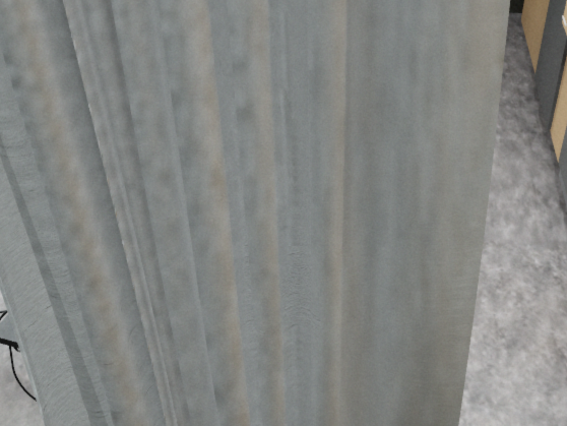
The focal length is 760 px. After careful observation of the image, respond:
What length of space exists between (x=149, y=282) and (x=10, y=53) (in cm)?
40.6

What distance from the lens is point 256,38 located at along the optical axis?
31.29 inches

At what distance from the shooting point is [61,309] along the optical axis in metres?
1.116

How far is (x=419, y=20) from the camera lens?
0.819 metres

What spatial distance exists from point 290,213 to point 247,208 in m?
0.160

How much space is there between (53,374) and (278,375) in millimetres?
426

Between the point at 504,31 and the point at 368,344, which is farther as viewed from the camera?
the point at 368,344

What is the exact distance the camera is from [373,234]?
42.31 inches

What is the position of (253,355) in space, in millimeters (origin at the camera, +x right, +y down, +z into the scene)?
(-49, 234, 1247)

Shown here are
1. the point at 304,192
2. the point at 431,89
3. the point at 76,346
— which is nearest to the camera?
the point at 431,89

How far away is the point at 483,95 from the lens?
88.1 centimetres

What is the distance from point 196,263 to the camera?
3.180 feet

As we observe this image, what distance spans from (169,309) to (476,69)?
52.5 centimetres

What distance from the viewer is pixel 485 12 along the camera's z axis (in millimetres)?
815

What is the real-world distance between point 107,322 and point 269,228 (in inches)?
9.69

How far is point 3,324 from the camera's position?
1.810 meters

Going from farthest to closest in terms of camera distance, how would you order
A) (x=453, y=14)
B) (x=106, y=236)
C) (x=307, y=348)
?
(x=307, y=348)
(x=106, y=236)
(x=453, y=14)

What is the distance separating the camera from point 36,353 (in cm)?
125.1

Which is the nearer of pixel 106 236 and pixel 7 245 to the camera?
pixel 106 236

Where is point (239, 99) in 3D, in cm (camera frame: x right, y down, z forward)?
(-5.0, -12.7, 84.6)

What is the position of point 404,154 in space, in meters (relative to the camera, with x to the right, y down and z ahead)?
(0.151, -0.073, 0.940)

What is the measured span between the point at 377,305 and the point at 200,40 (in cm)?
54.7

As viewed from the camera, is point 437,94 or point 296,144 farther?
point 296,144
